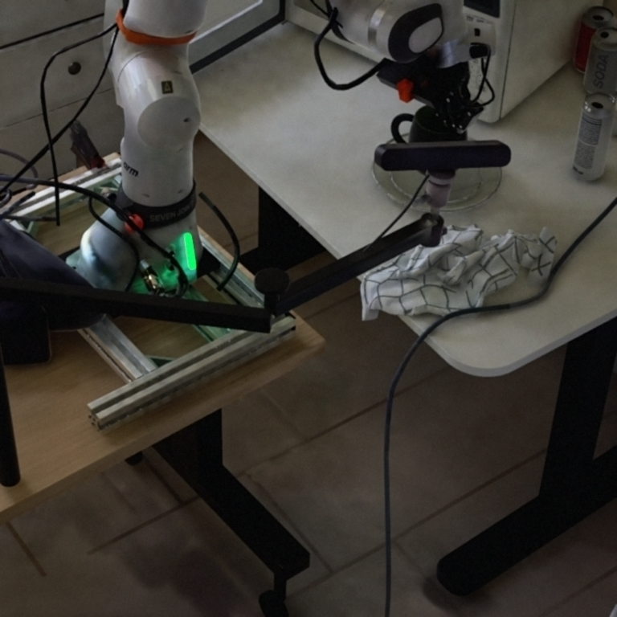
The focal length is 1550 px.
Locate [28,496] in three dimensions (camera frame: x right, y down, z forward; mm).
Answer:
(-399, 268, 2207)

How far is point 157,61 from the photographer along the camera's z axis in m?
2.242

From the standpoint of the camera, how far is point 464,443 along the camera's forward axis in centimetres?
330.5

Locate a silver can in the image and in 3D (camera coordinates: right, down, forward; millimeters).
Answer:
(591, 153), at (498, -272, 2718)

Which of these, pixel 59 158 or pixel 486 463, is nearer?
pixel 486 463

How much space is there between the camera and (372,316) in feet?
8.329

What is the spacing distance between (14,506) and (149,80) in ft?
2.087

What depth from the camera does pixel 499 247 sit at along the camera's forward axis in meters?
2.528

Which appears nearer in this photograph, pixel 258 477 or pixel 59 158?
pixel 258 477

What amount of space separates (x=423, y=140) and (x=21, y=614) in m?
1.190

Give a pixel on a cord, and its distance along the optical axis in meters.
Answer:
[221,283], 2.401 meters

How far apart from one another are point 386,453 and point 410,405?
778 millimetres

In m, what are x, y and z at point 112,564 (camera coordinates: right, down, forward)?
(-0.387, 0.504, 3.048)

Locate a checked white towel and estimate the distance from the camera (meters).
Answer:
(475, 262), 2.522 meters

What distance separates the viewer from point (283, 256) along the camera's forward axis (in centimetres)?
367.9

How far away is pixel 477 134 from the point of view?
2.856 metres

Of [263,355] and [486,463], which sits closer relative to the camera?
[263,355]

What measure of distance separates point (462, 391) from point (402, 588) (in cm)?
55.6

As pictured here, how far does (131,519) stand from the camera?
3131mm

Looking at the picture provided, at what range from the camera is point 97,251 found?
2.423 meters
